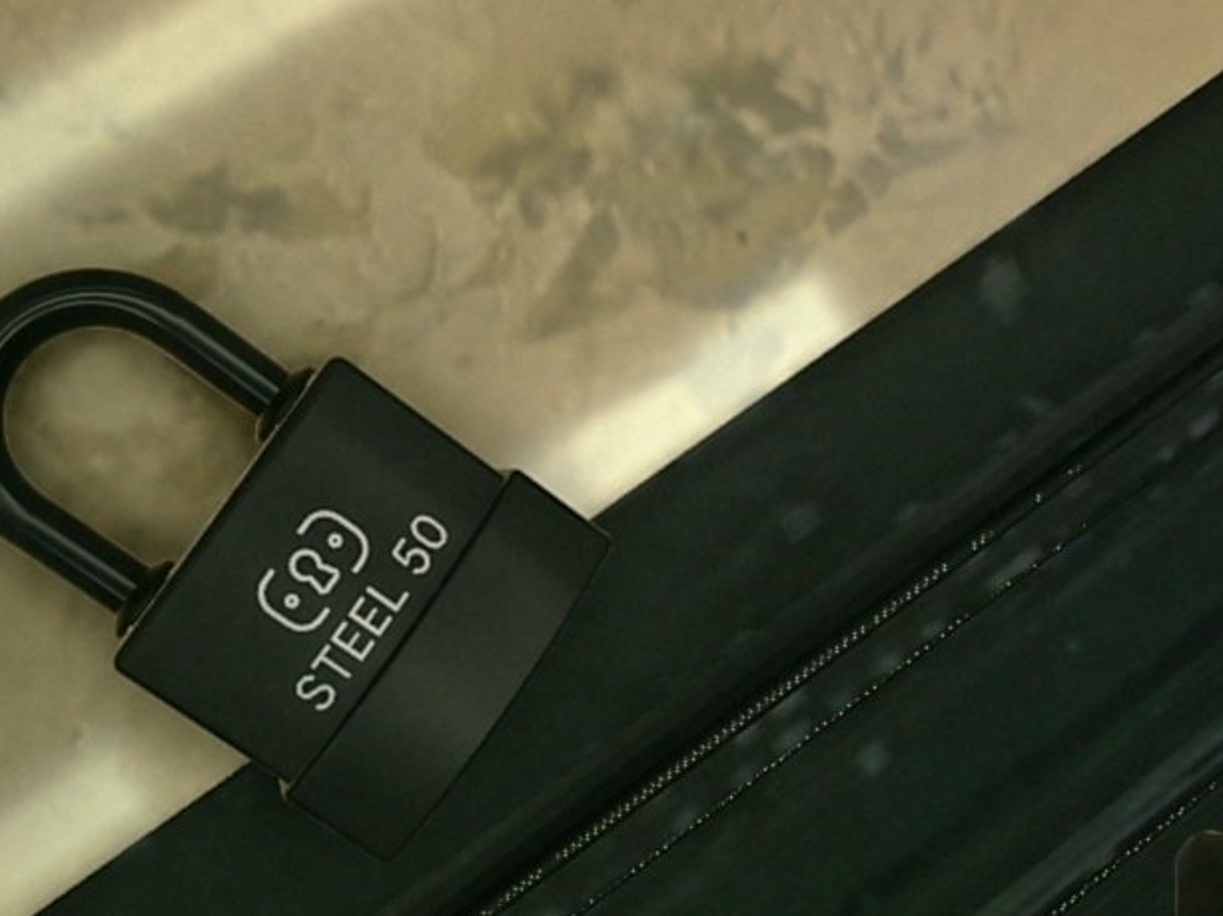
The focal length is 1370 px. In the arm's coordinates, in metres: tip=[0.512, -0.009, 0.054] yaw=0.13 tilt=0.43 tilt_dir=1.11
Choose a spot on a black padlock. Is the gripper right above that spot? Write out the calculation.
Black padlock: at (328, 663)
Where the gripper would land: (312, 581)
Gap right in the picture ≈ 0.002 m
Gap up in the picture ≈ -0.011 m
Picture right, in the arm's axes = (cos(yaw), sin(yaw)) = (cos(0.13), sin(0.13)) = (0.992, 0.130)
Picture up, in the arm's axes = (-sin(yaw), cos(yaw)) = (-0.130, 0.992)
Move = gap right * picture right + gap up * picture up = 0.002 * (0.992, 0.130) + (-0.011) * (-0.130, 0.992) = (0.003, -0.011) m
Target = tip + move = (0.512, -0.009) + (0.003, -0.011) = (0.515, -0.020) m
Length of the move = sqrt(0.003^2 + (-0.011)^2) = 0.011 m
Lined up (within 0.02 m)? 0.011 < 0.02, so yes
